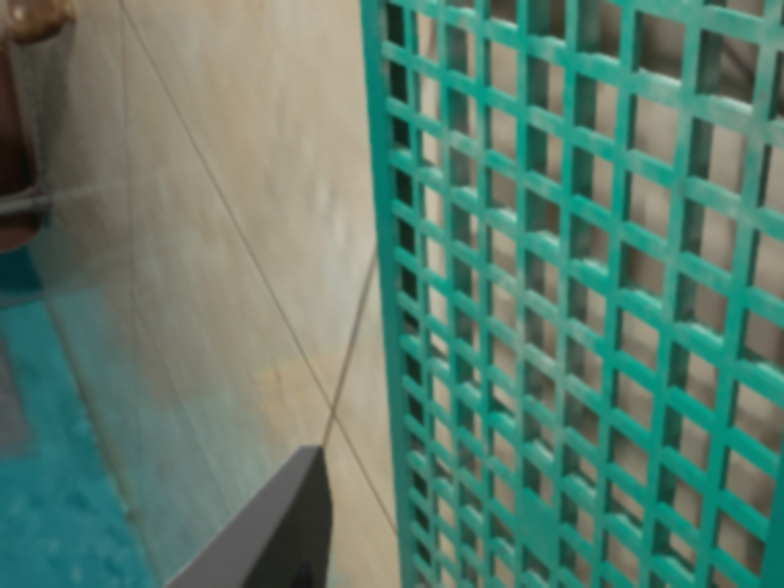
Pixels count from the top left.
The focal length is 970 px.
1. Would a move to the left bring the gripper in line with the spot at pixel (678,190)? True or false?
false
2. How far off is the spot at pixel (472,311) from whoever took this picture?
roughly 34.0 centimetres
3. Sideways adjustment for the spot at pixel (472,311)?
left 2.3 centimetres
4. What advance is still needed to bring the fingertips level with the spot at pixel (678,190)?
roughly 11.0 centimetres
